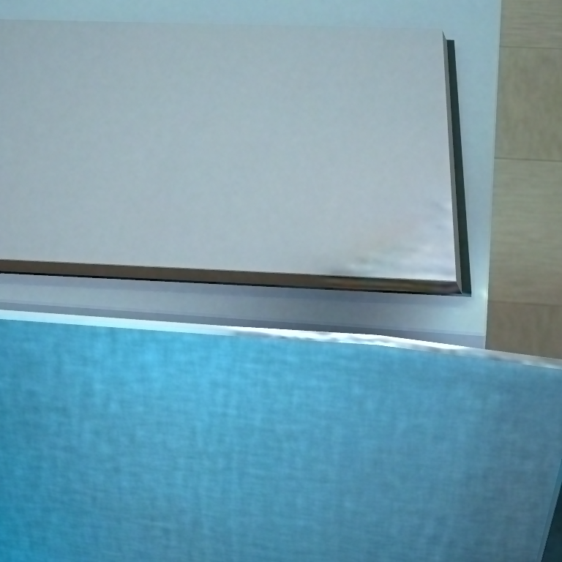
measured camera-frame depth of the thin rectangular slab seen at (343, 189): 0.582 m
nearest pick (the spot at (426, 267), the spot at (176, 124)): the spot at (426, 267)
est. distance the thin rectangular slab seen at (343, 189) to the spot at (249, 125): 0.073 m
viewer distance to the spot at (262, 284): 0.552 m
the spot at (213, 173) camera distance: 0.597 m
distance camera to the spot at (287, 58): 0.671 m
